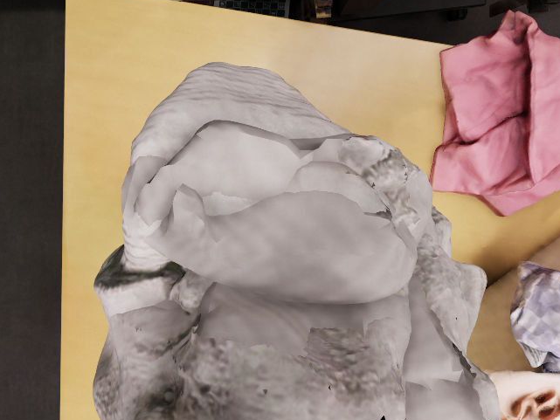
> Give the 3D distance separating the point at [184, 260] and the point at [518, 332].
About 33.7 cm.
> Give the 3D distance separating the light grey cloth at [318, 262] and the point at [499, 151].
About 36.7 cm.
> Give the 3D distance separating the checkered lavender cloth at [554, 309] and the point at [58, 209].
About 131.3 cm.
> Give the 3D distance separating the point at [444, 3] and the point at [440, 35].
About 11.7 cm.
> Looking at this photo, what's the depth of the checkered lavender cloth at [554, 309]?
About 34.4 cm.
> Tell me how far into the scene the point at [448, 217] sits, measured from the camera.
About 47.7 cm.
